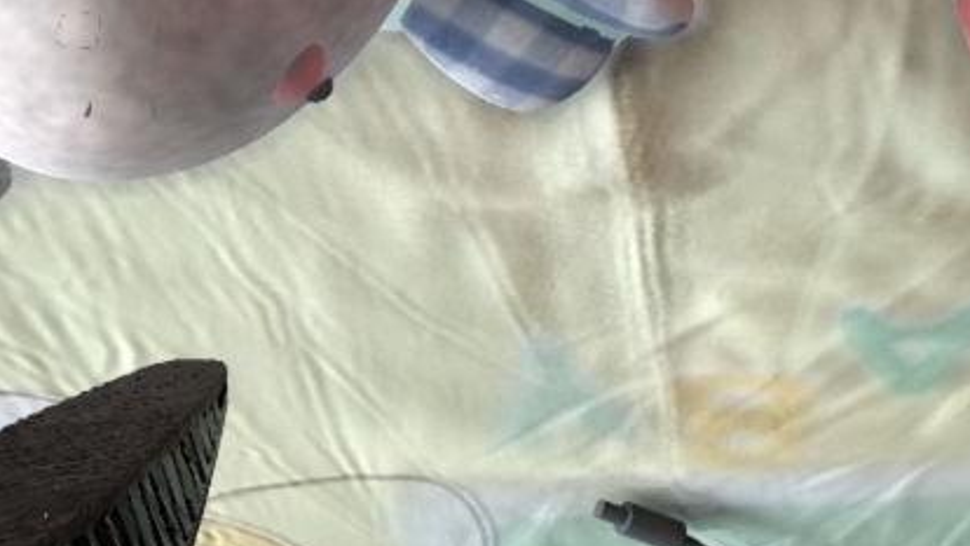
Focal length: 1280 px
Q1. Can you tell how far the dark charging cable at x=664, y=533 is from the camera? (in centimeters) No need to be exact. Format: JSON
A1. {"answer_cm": 35}

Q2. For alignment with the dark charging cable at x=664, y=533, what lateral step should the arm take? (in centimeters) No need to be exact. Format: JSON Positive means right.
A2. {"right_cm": 5}

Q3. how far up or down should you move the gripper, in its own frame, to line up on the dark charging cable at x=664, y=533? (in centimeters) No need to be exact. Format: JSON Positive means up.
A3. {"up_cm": -14}

